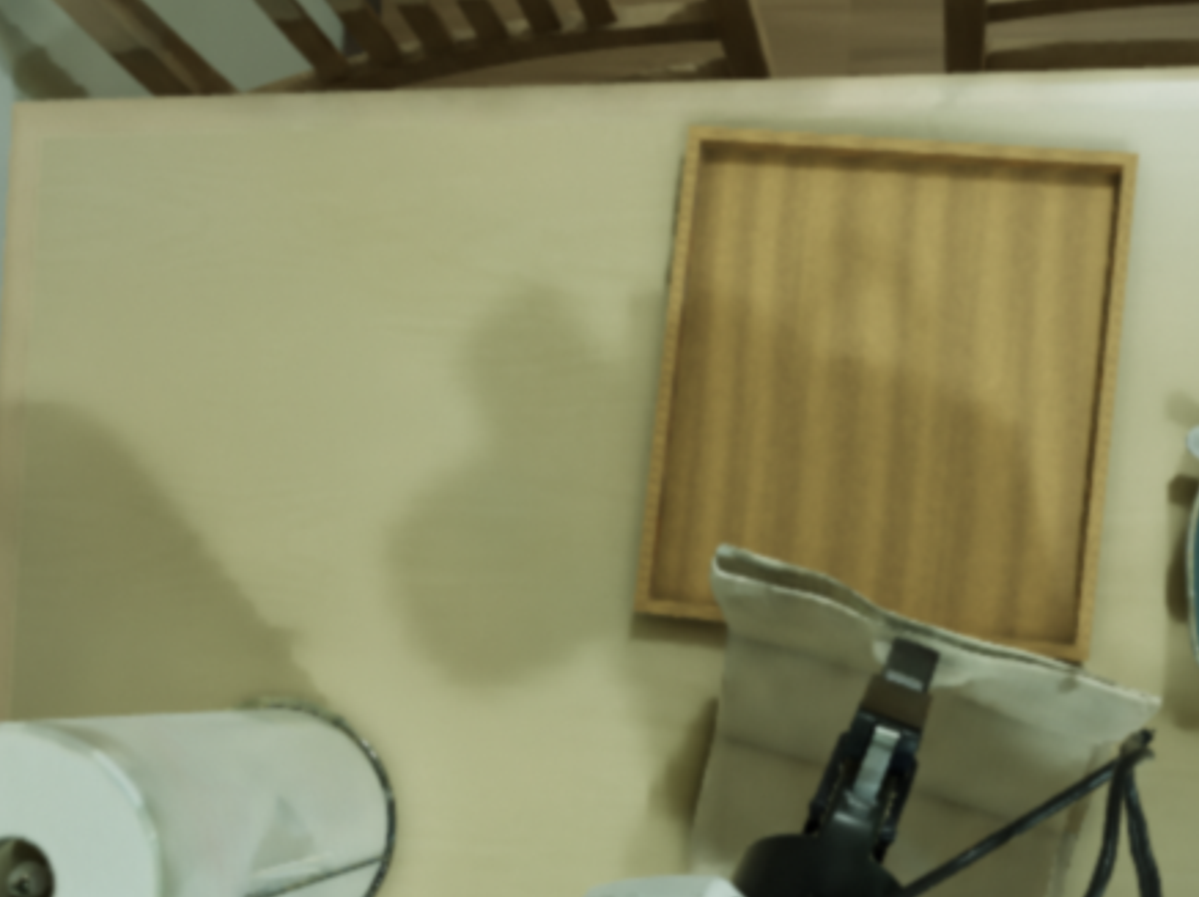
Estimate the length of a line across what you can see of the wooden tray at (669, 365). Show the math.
Real size ≈ 28.3 cm
Endpoints: (643, 597), (696, 139)
Apparent size = √((696 − 643)² + (597 − 139)²) = 461 px
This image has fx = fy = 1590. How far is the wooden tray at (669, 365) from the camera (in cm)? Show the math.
Depth = focal length × real size / apparent size = 1590 × 28.3 / 461 = 97.6 cm
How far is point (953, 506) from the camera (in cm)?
95.2
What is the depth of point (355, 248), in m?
1.029
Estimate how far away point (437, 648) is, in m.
1.002
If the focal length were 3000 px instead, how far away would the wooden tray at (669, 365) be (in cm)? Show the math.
Depth = focal length × real size / apparent size = 3000 × 28.3 / 461 = 184.2 cm
